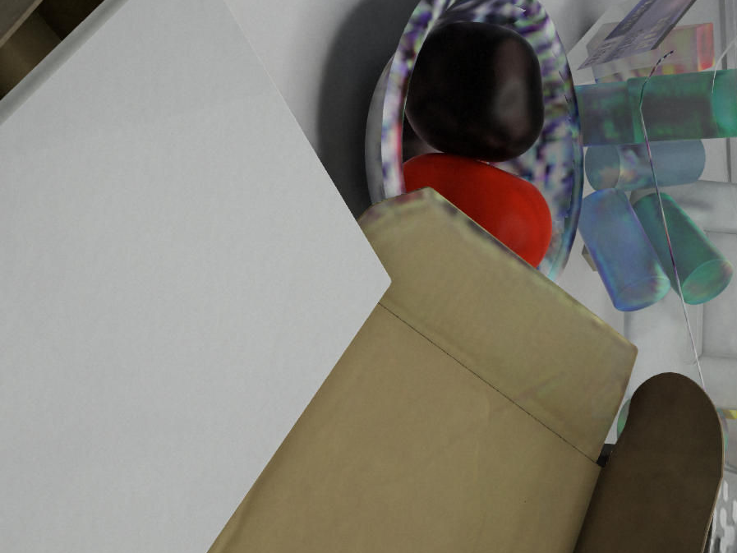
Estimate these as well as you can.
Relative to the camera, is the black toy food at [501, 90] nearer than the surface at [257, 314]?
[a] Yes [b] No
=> b
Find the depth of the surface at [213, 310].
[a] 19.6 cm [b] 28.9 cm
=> b
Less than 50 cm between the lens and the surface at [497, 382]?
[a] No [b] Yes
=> b
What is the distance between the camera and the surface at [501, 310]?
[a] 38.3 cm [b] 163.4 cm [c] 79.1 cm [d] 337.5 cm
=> a
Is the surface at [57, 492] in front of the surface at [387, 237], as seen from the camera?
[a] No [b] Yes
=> b
